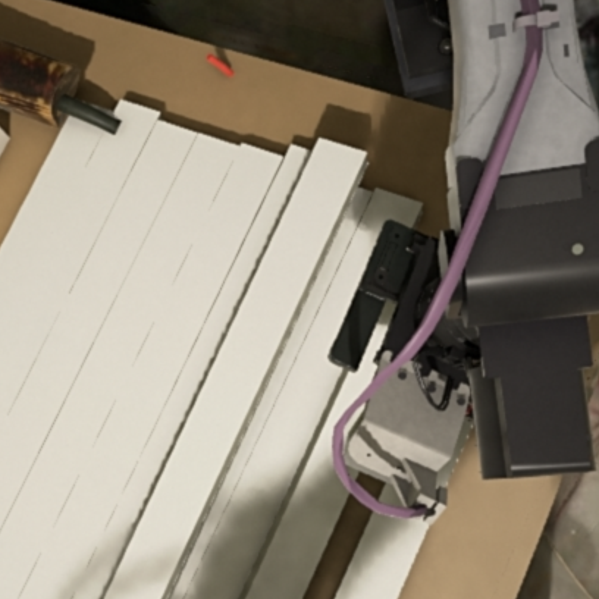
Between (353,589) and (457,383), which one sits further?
(353,589)

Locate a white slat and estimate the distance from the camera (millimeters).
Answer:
(18, 543), 692 millimeters

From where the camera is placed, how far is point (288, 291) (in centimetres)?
68.8

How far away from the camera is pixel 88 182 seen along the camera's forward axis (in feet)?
2.58

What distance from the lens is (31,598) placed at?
26.63 inches

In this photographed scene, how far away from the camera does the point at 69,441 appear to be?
0.71 meters

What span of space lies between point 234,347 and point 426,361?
194 mm

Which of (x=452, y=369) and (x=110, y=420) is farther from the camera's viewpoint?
(x=110, y=420)

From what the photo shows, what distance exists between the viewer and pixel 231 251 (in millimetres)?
746

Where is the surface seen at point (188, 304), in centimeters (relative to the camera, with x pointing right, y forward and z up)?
(-9.6, 73.6, -0.5)

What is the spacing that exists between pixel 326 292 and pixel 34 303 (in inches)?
10.31

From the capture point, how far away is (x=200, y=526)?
657 mm

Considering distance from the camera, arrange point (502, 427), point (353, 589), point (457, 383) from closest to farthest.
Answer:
point (502, 427)
point (457, 383)
point (353, 589)

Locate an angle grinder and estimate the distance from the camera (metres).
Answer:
[33,91], 0.787 metres

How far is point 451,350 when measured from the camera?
0.50m

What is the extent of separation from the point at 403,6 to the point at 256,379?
1.229ft

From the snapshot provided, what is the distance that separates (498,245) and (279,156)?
422 mm

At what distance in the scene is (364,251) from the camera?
0.73 meters

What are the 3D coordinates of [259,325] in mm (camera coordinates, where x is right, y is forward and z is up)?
(-32, 683, -21)
